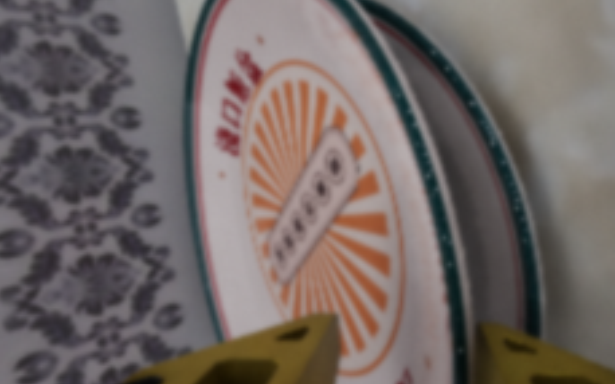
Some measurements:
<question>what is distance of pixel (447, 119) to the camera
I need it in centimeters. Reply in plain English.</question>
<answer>Pixel (447, 119) is at a depth of 11.3 cm.</answer>
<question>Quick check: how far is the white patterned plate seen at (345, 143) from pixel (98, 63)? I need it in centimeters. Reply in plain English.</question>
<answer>The white patterned plate seen at (345, 143) and pixel (98, 63) sit about 19.9 cm from each other.</answer>
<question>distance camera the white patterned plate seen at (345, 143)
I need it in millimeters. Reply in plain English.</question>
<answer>The white patterned plate seen at (345, 143) appears at a camera distance of 134 mm.</answer>
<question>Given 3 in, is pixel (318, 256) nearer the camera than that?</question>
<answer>no</answer>
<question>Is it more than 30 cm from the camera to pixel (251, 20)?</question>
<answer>no</answer>
